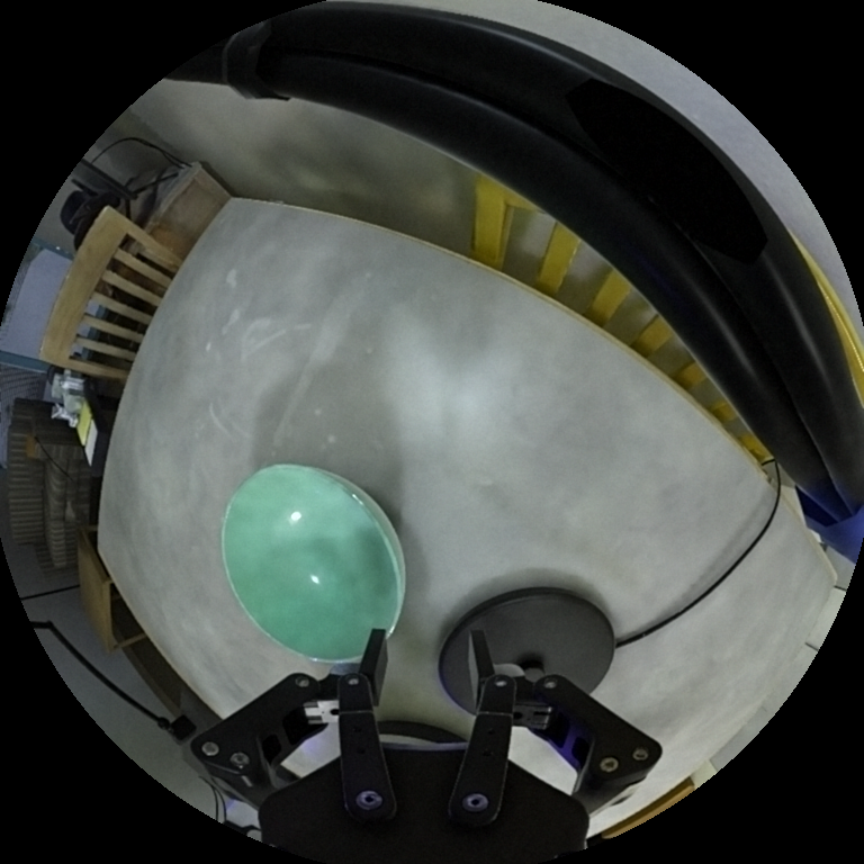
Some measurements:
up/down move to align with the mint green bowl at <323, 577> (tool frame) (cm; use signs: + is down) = 1.1
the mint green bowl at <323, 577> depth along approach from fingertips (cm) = 10.9
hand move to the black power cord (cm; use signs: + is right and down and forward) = [22.0, 6.3, 5.9]
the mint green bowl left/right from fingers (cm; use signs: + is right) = -9.4
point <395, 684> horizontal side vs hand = left
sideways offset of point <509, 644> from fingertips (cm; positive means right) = 6.5
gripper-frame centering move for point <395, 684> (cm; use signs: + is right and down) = [-3.4, 13.2]
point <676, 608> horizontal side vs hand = right
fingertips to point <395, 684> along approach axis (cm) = 10.9
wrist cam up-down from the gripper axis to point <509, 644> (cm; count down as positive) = 5.7
